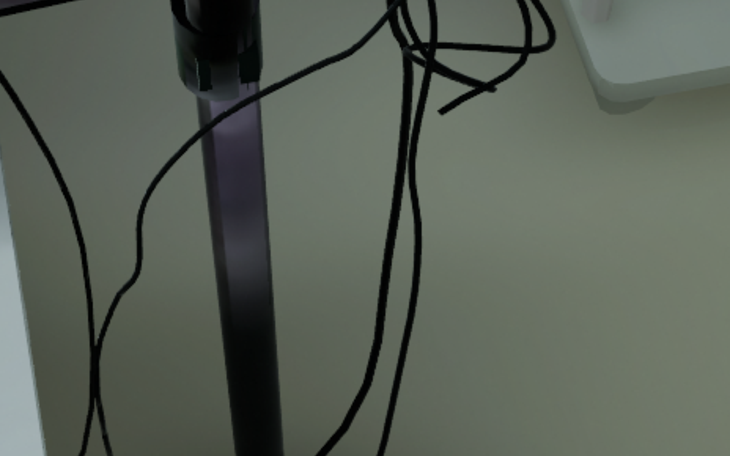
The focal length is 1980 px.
Input: Could you estimate how far point x=21, y=423 is from the camera (cm)? Return JSON.
Output: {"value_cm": 108.4}
Input: is the camera less than 300 cm away from point x=247, y=178
Return JSON.
Output: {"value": true}
Input: Camera-to-point x=84, y=261 range (cm)? Return JSON.
Output: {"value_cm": 140.4}
Input: How far off is point x=250, y=329 from whoever took this picture (cm)? Return JSON.
Output: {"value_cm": 130.2}
